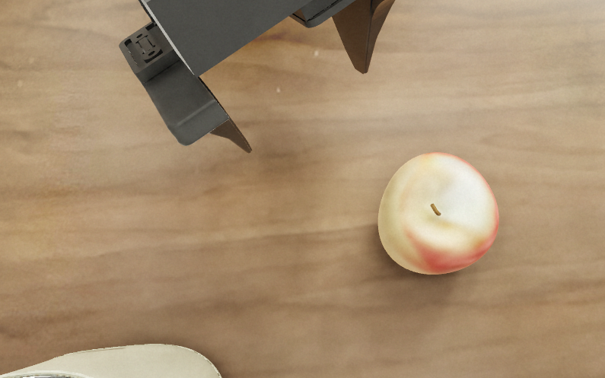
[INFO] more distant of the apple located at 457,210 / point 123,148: point 123,148
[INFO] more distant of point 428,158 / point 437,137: point 437,137
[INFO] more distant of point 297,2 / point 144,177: point 144,177
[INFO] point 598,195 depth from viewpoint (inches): 15.9
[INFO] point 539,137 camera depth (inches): 16.2
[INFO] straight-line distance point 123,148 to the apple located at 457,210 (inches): 8.4
